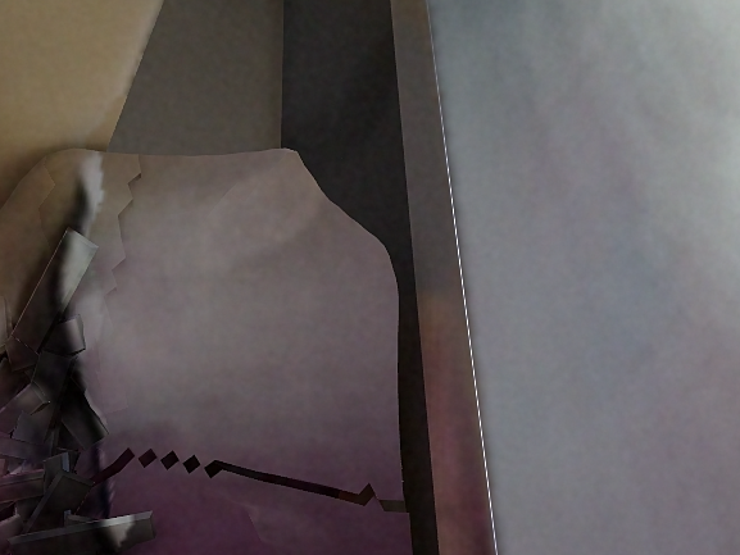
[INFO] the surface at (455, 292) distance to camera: 0.23 m.
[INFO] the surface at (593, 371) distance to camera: 0.23 m.
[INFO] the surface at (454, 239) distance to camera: 0.24 m.
